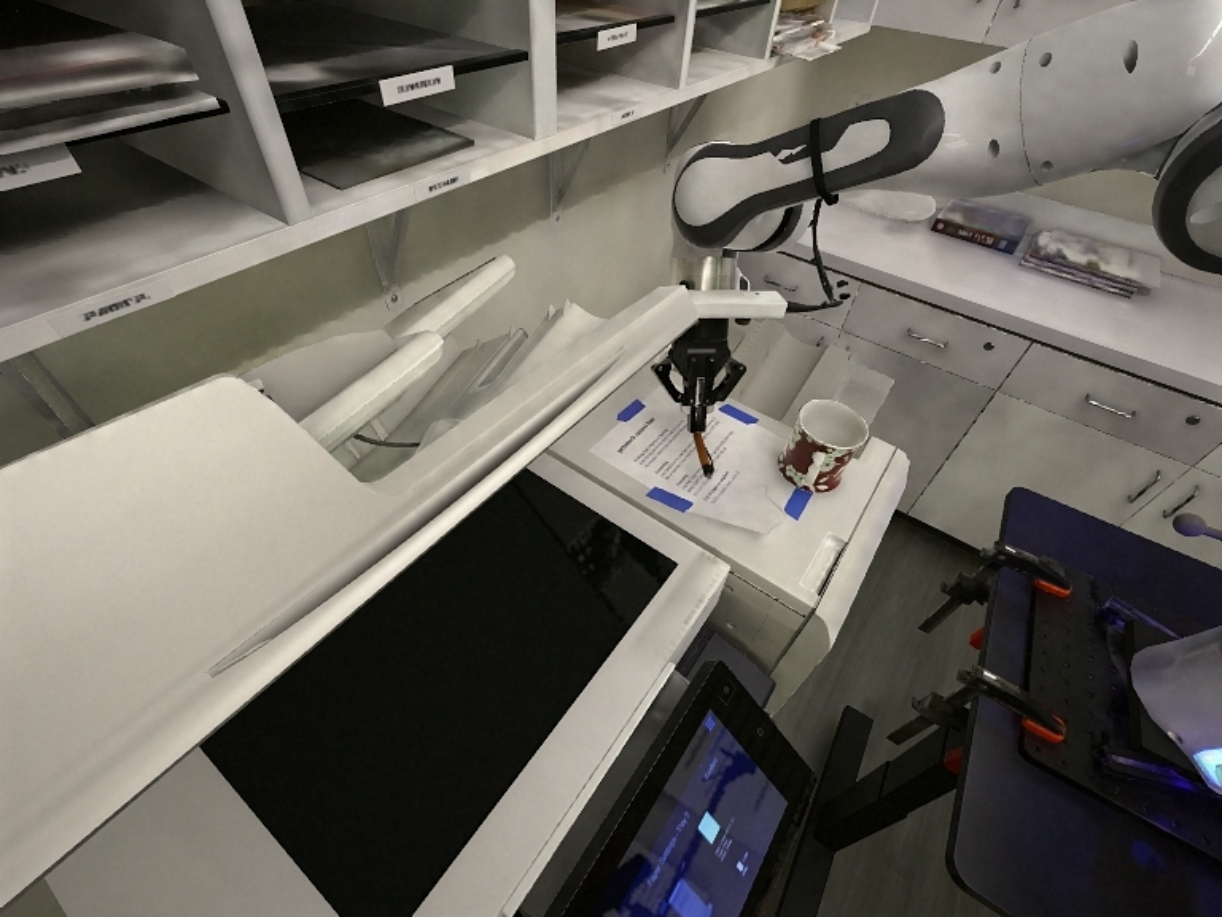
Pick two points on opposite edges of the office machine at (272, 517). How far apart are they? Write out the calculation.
Actual size ~ 12.6 cm
Opposite edges: (168, 395), (354, 613)
Size in pixels = sqrt((354 - 168)**2 + (613 - 395)**2) = 287 px
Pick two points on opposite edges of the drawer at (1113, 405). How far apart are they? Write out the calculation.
Actual size ~ 15.9 cm
Opposite edges: (1104, 431), (1126, 374)
Size in pixels = sqrt((1126 - 1104)**2 + (431 - 374)**2) = 61 px
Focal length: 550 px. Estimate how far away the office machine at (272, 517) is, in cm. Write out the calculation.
Depth = focal length * actual size / size in pixels = 550 * 12.6 / 287 = 24.1 cm
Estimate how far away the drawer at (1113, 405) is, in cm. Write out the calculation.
Depth = focal length * actual size / size in pixels = 550 * 15.9 / 61 = 143.4 cm
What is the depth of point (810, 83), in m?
1.81
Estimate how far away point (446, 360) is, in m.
0.72
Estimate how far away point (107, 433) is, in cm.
21.7
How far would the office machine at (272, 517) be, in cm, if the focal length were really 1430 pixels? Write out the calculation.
Depth = focal length * actual size / size in pixels = 1430 * 12.6 / 287 = 62.8 cm
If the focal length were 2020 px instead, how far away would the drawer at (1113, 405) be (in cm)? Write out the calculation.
Depth = focal length * actual size / size in pixels = 2020 * 15.9 / 61 = 526.5 cm
